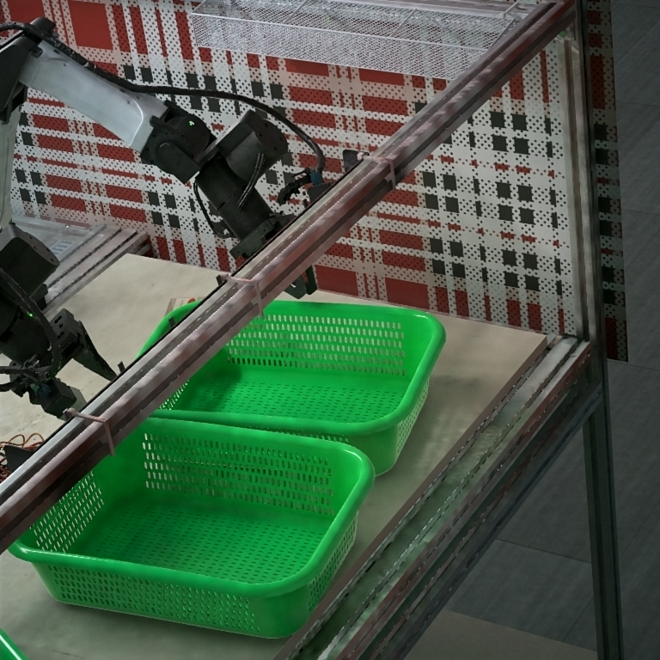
| depth to the green basket at (338, 404) | 2.34 metres. |
| sensor-to-point at (212, 193) distance | 2.37 metres. |
| the point at (585, 571) observed depth | 3.20 metres. |
| distance from the green basket at (338, 404) to the point at (3, 201) | 0.54 metres. |
| range to the point at (3, 201) | 2.48 metres. |
